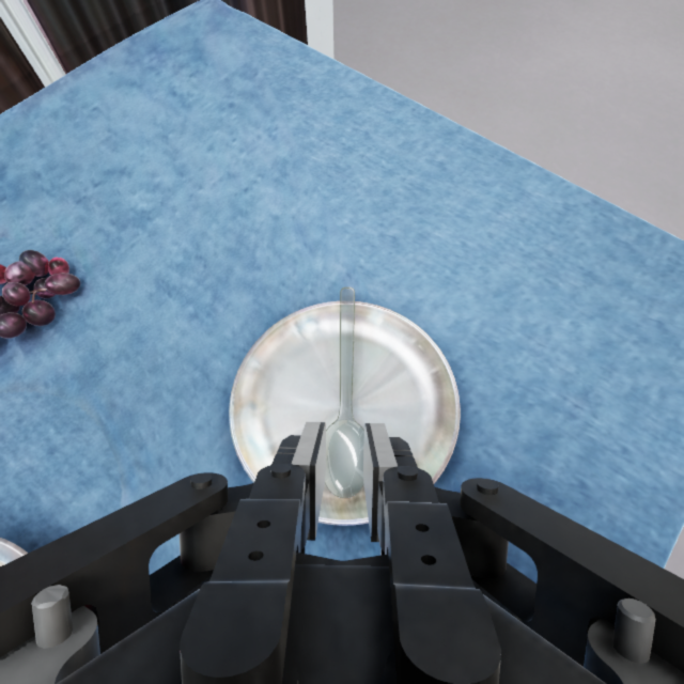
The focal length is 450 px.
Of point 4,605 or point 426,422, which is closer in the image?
point 4,605

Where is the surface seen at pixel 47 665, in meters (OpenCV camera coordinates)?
(-0.044, 0.048, 0.067)

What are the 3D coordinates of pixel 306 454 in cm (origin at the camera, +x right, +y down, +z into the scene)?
(-1.0, 3.2, 12.6)

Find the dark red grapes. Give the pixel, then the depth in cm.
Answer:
[27, 260], 30.7 cm

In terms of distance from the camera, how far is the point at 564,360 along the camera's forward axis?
0.976 feet

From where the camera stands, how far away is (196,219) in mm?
350

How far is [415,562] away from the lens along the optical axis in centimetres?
7.2

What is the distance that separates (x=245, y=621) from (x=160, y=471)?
0.236 meters

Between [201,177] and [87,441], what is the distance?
0.727ft

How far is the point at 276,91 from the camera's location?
415 mm

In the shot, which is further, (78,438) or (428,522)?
(78,438)

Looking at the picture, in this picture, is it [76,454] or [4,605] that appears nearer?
[4,605]

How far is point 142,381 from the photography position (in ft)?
0.958

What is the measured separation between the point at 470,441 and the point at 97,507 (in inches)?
8.80

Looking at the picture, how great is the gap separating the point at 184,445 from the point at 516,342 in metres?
0.226

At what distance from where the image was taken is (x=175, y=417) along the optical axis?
0.282 metres

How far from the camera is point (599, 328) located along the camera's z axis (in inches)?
12.11

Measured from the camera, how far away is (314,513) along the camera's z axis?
0.399 feet
